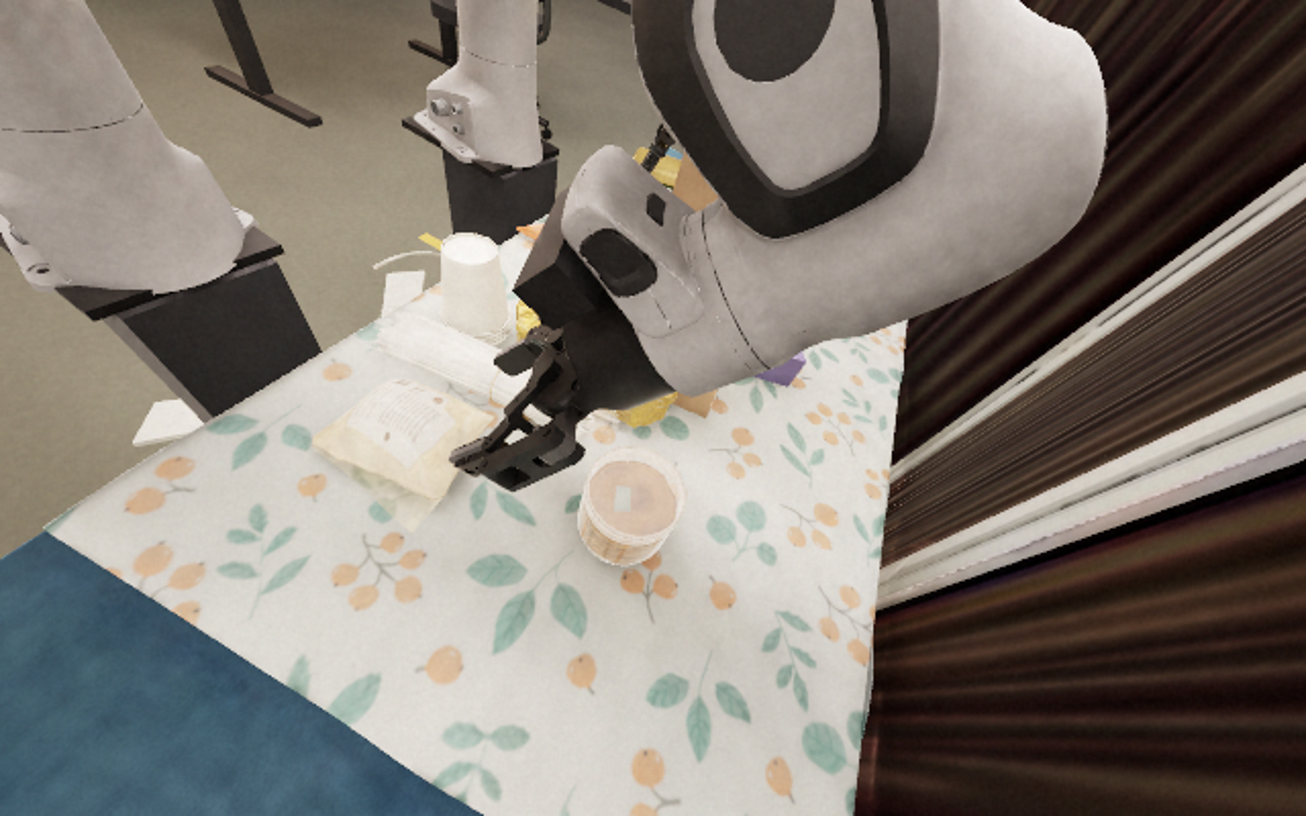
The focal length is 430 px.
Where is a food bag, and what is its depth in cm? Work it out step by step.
Pixel: (400, 474)
Edges: (363, 399), (454, 477)
Span in the image = √((454 − 363)² + (477 − 399)²) = 120 px
Physical span ≈ 9.9 cm
Distance from the camera = focal length × physical span / span in the image = 430 × 9.9 / 120 = 35.5 cm
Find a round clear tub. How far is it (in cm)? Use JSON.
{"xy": [592, 537], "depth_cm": 35.1}
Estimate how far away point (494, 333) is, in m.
0.48
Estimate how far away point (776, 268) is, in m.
0.17
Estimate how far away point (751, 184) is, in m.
0.14
